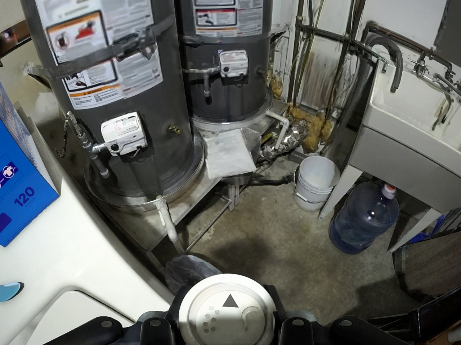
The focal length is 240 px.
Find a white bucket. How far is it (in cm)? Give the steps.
Location: (316, 169)
Edges: (298, 205), (327, 158)
Size in pixels = sqrt((327 - 298)^2 + (205 - 158)^2) = 55 px
Physical size ≈ 33.2 cm
Distance = focal length * physical size / size in pixels = 240 * 33.2 / 55 = 144.9 cm
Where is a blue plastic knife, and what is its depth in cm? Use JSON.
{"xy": [9, 289], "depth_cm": 22.0}
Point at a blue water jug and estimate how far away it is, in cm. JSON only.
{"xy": [373, 204], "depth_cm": 91.5}
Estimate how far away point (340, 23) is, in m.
0.920
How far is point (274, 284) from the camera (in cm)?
109.7
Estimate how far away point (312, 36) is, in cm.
104.1
